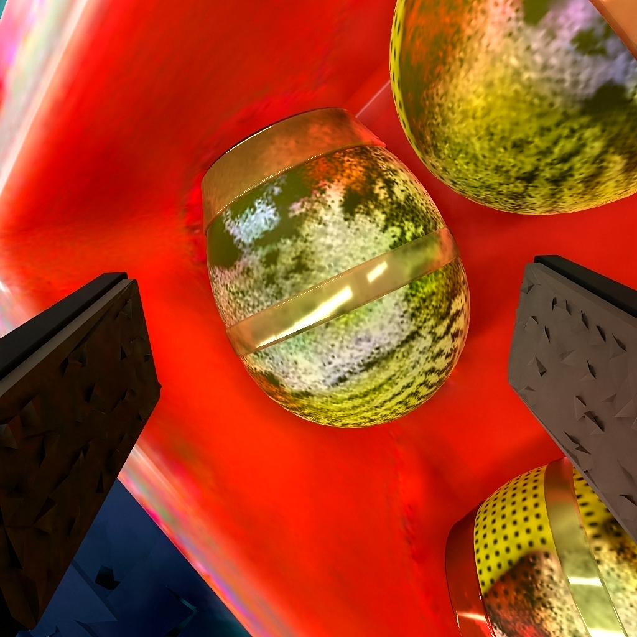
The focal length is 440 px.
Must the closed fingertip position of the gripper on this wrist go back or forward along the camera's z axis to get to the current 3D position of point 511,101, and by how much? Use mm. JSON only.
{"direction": "back", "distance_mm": 28}

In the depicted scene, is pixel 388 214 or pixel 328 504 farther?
pixel 328 504

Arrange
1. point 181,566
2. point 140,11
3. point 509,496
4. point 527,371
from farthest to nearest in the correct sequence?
point 181,566 > point 509,496 > point 527,371 > point 140,11

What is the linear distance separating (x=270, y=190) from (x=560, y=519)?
88 mm

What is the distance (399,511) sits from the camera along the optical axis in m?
0.122

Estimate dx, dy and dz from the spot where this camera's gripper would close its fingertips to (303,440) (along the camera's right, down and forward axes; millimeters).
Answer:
(-7, 28, 30)

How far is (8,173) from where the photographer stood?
0.072 meters

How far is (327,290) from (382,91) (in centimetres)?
6.2

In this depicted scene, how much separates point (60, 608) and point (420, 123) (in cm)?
27.6

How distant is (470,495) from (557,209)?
0.338ft

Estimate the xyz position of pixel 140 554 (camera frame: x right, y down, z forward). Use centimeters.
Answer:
(-8.9, 11.8, 22.2)

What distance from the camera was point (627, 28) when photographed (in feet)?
0.153

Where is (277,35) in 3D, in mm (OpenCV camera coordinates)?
(-7, -49, 76)

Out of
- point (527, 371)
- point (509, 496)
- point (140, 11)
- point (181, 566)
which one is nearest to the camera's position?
point (140, 11)

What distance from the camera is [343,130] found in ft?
0.273

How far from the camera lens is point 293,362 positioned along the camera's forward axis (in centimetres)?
8.0

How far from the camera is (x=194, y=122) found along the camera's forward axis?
84 mm

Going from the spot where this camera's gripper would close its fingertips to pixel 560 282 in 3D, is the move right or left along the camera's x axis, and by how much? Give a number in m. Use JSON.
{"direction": "right", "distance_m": 0.034}

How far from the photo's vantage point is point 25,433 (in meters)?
0.046

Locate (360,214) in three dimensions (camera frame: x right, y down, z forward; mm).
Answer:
(7, -18, 76)

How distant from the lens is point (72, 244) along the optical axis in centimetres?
9.3

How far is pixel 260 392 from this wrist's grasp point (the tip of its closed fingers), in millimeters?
37

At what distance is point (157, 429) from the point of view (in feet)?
0.298

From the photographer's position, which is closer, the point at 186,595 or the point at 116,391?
the point at 116,391

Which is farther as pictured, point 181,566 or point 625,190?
point 181,566

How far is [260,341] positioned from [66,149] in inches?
1.77

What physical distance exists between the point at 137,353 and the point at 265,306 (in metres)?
0.023
